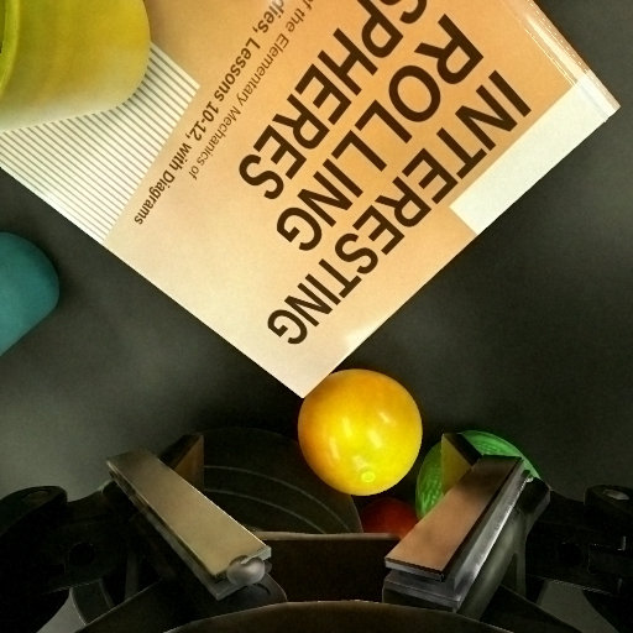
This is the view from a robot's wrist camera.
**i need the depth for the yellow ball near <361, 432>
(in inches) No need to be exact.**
Depth: 8 inches.

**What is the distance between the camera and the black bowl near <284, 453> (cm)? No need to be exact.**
About 24 centimeters from the camera.

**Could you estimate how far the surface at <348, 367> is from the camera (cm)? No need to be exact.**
Looks like 26 centimeters.

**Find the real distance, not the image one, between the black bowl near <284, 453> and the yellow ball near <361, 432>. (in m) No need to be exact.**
approx 0.05 meters

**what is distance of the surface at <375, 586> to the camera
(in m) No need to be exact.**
Roughly 0.07 meters.

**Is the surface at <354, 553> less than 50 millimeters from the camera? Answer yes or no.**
no

